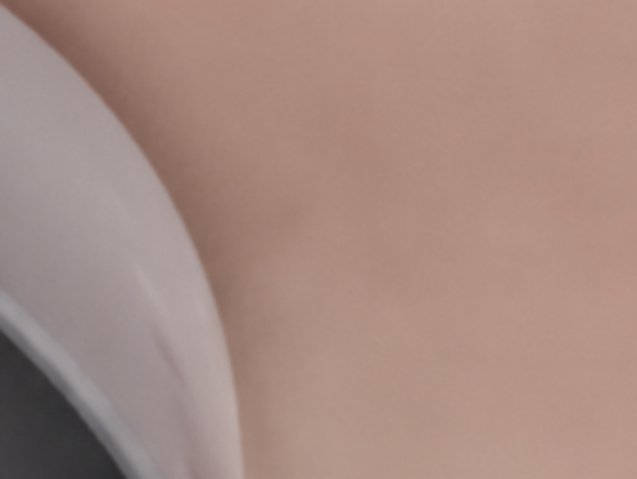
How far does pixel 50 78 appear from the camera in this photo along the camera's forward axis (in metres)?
0.186

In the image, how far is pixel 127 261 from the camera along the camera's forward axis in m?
0.168

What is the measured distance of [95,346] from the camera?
145mm

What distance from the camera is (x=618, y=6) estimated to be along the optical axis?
8.03 inches

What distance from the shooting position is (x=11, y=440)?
0.691ft

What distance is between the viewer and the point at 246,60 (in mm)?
205

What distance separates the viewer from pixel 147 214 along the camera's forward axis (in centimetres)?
18.5
